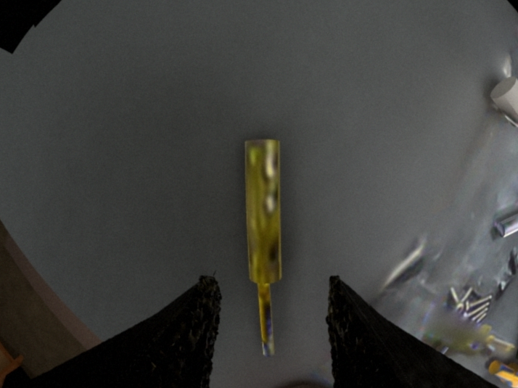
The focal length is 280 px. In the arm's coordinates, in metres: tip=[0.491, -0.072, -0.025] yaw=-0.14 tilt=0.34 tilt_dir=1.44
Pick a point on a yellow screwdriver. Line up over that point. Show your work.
Yellow screwdriver: at (266, 216)
Going straight down, the gripper lands at: (274, 267)
Error right in the picture ≈ -0.003 m
Error up in the picture ≈ 0.025 m
Picture right, in the arm's axes = (cos(yaw), sin(yaw)) = (cos(-0.14), sin(-0.14)) = (0.990, -0.140)
Picture up, in the arm's axes = (-sin(yaw), cos(yaw)) = (0.140, 0.990)
Move = error right · picture right + error up · picture up = -0.003 · (0.990, -0.140) + 0.025 · (0.140, 0.990) = (0.001, 0.025) m
Target = tip + move = (0.491, -0.072) + (0.001, 0.025) = (0.492, -0.047) m
Distance to move = √(0.001² + 0.025²) = 0.025 m
Already lined up (within 0.02 m)? 0.025 ≥ 0.02, so no
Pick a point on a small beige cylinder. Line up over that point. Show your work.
Small beige cylinder: at (517, 97)
Going straight down, the gripper lands at: (274, 267)
Error right in the picture ≈ 0.134 m
Error up in the picture ≈ 0.096 m
Picture right, in the arm's axes = (cos(yaw), sin(yaw)) = (cos(-0.14), sin(-0.14)) = (0.990, -0.140)
Picture up, in the arm's axes = (-sin(yaw), cos(yaw)) = (0.140, 0.990)
Move = error right · picture right + error up · picture up = 0.134 · (0.990, -0.140) + 0.096 · (0.140, 0.990) = (0.146, 0.076) m
Target = tip + move = (0.491, -0.072) + (0.146, 0.076) = (0.637, 0.004) m
Distance to move = √(0.146² + 0.076²) = 0.165 m
Already lined up (within 0.02 m)? 0.165 ≥ 0.02, so no
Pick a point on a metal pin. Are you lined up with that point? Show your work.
Metal pin: at (510, 225)
Going straight down, the gripper lands at: (274, 267)
Error right in the picture ≈ 0.144 m
Error up in the picture ≈ 0.020 m
Picture right, in the arm's axes = (cos(yaw), sin(yaw)) = (cos(-0.14), sin(-0.14)) = (0.990, -0.140)
Picture up, in the arm's axes = (-sin(yaw), cos(yaw)) = (0.140, 0.990)
Move = error right · picture right + error up · picture up = 0.144 · (0.990, -0.140) + 0.020 · (0.140, 0.990) = (0.145, 0.000) m
Target = tip + move = (0.491, -0.072) + (0.145, 0.000) = (0.636, -0.072) m
Distance to move = √(0.145² + 0.000²) = 0.145 m
Lined up (within 0.02 m)? 0.145 ≥ 0.02, so no
